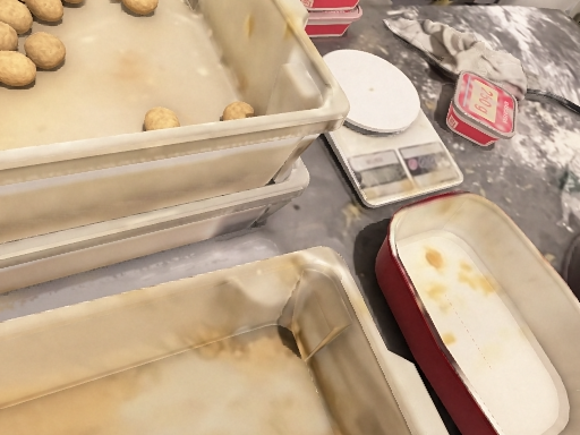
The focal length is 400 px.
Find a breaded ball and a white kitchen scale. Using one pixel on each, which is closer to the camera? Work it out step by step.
Breaded ball: at (14, 62), depth ≈ 30.2 cm
White kitchen scale: at (412, 156), depth ≈ 49.3 cm
Compare the depths: 30.2 < 49.3
Answer: breaded ball
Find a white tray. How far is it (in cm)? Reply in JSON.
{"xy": [152, 237], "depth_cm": 32.0}
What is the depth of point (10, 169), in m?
0.183
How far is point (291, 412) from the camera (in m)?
0.314
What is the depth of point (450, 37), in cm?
65.4
